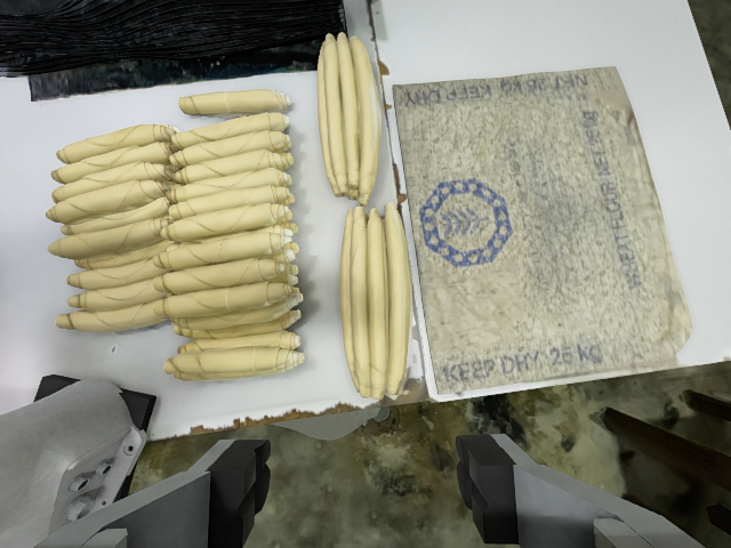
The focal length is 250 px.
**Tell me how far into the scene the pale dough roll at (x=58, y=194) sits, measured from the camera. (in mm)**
392 mm

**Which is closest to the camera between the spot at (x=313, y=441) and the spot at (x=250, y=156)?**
The spot at (x=250, y=156)

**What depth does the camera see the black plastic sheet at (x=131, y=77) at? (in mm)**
469 mm

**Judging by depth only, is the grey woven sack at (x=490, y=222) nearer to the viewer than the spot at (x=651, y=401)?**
Yes

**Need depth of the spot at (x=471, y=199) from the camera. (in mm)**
448 mm

